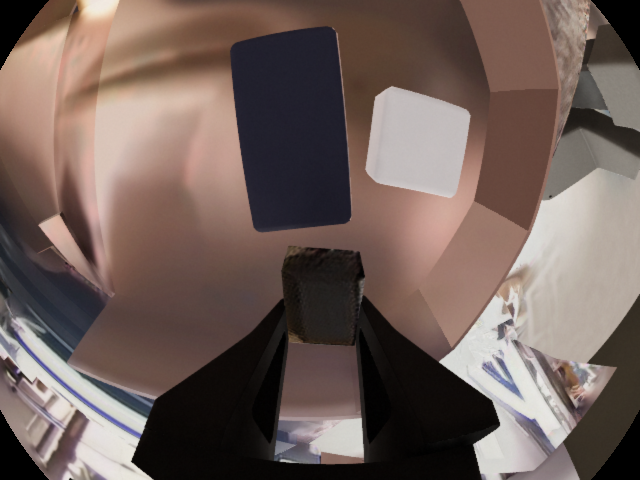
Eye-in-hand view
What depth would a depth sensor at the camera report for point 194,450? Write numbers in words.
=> Thirty-one millimetres
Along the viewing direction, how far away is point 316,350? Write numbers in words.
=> One hundred sixty-five millimetres
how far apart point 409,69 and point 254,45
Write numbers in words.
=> Seventy-eight millimetres
